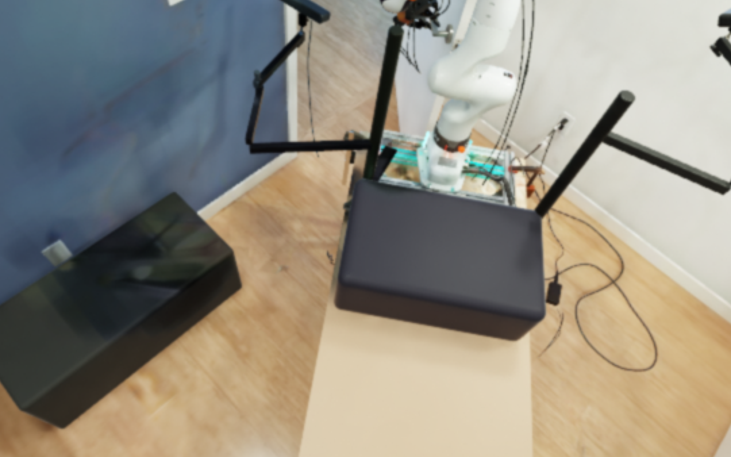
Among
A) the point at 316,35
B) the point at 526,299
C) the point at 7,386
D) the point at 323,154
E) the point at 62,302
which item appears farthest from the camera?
the point at 316,35

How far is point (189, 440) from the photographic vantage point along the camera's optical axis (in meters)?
1.936

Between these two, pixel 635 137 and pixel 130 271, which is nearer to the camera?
pixel 130 271

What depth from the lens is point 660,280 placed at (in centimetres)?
255.0

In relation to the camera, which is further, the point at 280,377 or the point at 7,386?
the point at 280,377

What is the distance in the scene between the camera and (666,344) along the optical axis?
2.377 m

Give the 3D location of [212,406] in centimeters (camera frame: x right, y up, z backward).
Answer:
(-60.9, -70.8, -200.9)

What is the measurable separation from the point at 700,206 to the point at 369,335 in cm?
166.9

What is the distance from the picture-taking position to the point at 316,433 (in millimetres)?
1320

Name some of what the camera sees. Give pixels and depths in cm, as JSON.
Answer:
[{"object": "black case", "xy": [146, 258], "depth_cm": 193.2}]

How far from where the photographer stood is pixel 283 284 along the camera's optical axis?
2312 mm

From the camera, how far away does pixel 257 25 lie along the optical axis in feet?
6.135

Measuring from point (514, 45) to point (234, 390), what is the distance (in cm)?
198.2

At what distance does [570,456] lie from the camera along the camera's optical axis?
81.56 inches

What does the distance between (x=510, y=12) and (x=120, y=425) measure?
194.2cm

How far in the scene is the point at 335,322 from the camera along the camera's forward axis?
4.869 ft

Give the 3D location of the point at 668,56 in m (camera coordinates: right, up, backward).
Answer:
(1.139, 0.648, -1.995)

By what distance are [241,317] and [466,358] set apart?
1.111m
